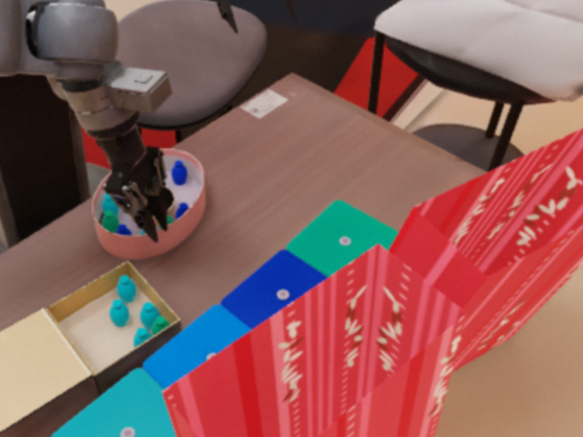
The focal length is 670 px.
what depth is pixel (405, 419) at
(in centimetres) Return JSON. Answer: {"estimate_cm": 55.6}
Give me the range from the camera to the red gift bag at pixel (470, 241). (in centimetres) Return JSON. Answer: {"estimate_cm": 75.8}
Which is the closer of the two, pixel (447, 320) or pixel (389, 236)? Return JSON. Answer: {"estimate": "pixel (447, 320)"}
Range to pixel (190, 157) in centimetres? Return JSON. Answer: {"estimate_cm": 108.5}
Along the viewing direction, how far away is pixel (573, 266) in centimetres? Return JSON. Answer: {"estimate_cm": 70.5}
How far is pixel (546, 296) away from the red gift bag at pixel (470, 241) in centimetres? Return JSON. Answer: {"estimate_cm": 9.8}
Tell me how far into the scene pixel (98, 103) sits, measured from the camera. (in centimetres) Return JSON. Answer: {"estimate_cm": 72.9}
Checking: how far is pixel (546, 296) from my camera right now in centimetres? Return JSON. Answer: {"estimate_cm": 75.3}
